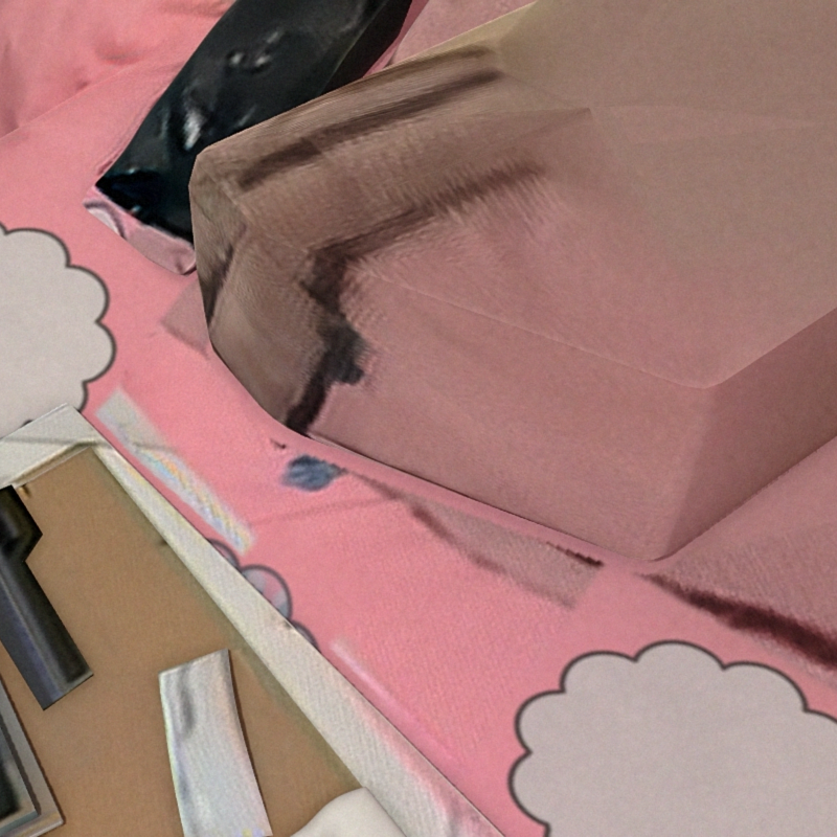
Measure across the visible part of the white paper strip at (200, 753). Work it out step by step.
True size ≈ 4.4 cm
Edge pixels: (169, 761), (244, 742)
Size in pixels = √((244 − 169)² + (761 − 742)²) = 77 px
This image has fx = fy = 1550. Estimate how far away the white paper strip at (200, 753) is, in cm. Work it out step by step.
Distance = focal length × true size / size in pixels = 1550 × 4.4 / 77 = 88.6 cm
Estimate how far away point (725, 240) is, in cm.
86.0
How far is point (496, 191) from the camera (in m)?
0.871
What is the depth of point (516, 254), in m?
0.851
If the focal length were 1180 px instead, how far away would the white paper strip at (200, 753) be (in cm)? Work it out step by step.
Distance = focal length × true size / size in pixels = 1180 × 4.4 / 77 = 67.4 cm
